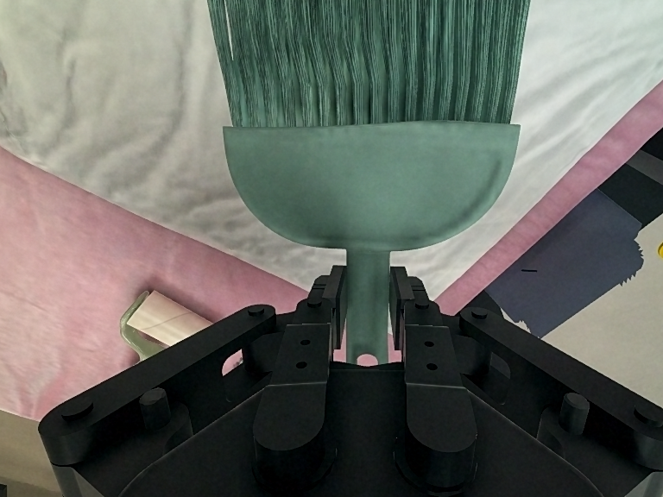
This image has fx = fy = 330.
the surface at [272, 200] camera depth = 0.14 meters
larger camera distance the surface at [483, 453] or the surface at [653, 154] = the surface at [653, 154]
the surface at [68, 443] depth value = 0.07 meters
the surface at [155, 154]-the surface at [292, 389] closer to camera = the surface at [292, 389]
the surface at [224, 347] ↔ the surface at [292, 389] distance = 0.04 meters
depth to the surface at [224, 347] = 0.10 meters
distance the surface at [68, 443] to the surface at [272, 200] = 0.10 meters
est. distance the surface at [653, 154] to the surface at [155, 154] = 0.58 meters
